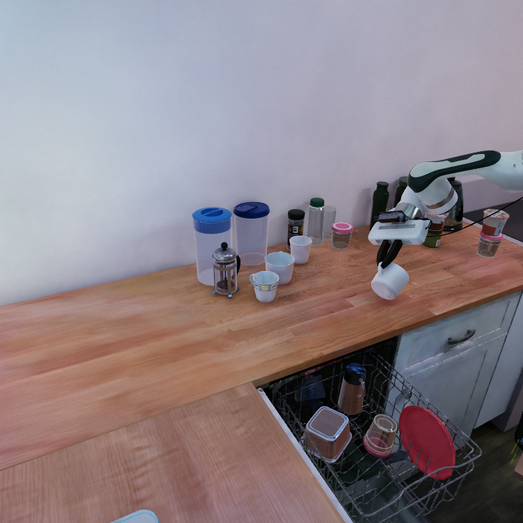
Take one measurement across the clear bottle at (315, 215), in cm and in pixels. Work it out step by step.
Real span ≈ 19.7 cm
Edge pixels: (314, 246), (316, 197)
Span in the image = sqrt((316 - 314)^2 + (246 - 197)^2) = 49 px
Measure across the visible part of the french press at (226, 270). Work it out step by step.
Real span ≈ 17.2 cm
Edge pixels: (226, 242), (226, 294)
Span in the image = 294 - 242 = 52 px
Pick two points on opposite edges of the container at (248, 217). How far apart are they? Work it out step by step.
Real span ≈ 23.5 cm
Edge pixels: (251, 201), (251, 265)
Span in the image = 265 - 201 = 64 px
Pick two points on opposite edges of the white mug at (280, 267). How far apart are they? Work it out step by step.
Real span ≈ 9.2 cm
Edge pixels: (265, 267), (292, 267)
Span in the image = 292 - 265 = 27 px
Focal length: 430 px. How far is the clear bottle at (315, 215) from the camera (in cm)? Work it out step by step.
Distance = focal length * real span / span in the image = 430 * 19.7 / 49 = 172.9 cm
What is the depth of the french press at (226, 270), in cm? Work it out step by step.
Distance = focal length * real span / span in the image = 430 * 17.2 / 52 = 142.2 cm
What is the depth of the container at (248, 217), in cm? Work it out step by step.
Distance = focal length * real span / span in the image = 430 * 23.5 / 64 = 157.9 cm
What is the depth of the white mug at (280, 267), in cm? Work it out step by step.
Distance = focal length * real span / span in the image = 430 * 9.2 / 27 = 146.5 cm
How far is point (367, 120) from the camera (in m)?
1.677
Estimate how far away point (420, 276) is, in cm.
152.9
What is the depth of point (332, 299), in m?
1.393
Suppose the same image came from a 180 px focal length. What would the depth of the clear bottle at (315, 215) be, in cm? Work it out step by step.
Distance = focal length * real span / span in the image = 180 * 19.7 / 49 = 72.4 cm
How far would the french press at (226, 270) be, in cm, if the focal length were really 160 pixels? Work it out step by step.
Distance = focal length * real span / span in the image = 160 * 17.2 / 52 = 52.9 cm
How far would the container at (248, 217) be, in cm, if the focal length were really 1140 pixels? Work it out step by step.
Distance = focal length * real span / span in the image = 1140 * 23.5 / 64 = 418.6 cm
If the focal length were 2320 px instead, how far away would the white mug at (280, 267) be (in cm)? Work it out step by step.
Distance = focal length * real span / span in the image = 2320 * 9.2 / 27 = 790.5 cm
